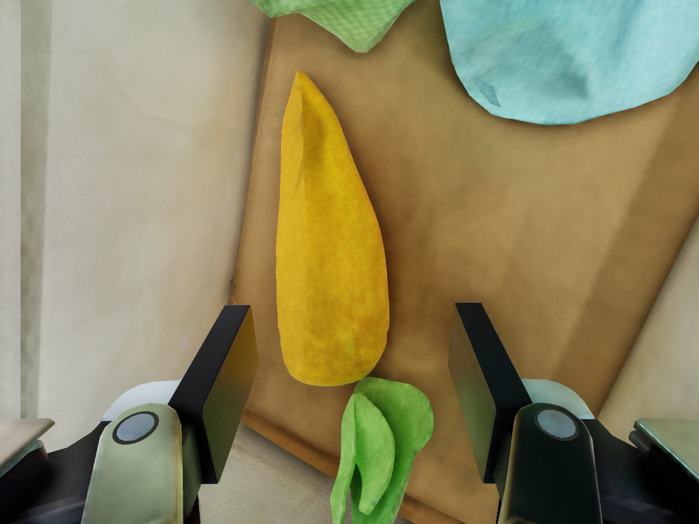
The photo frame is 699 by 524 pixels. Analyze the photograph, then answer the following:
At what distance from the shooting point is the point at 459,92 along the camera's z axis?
12.3 cm

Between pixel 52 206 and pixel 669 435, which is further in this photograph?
pixel 52 206

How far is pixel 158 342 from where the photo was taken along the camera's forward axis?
14.8 centimetres

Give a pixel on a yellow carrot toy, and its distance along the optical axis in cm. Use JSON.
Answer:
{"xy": [333, 211], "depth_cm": 12.3}

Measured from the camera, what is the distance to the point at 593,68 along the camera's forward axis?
10.1 centimetres

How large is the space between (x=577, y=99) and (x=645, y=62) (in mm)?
17

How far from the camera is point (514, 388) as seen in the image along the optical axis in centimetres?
7.7

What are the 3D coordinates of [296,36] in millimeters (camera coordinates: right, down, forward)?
(-19, -80, 145)

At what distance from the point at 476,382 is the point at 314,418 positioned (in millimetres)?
105

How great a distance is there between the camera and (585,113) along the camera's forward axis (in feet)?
0.35

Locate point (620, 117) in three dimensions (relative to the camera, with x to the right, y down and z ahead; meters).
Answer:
(0.076, -0.040, 0.110)

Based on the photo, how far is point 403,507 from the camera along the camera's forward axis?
15.8 centimetres

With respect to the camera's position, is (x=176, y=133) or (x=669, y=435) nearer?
(x=669, y=435)

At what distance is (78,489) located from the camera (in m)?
0.06

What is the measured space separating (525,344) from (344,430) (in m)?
0.07

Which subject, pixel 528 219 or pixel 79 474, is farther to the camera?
pixel 528 219

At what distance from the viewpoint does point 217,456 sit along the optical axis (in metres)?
0.08
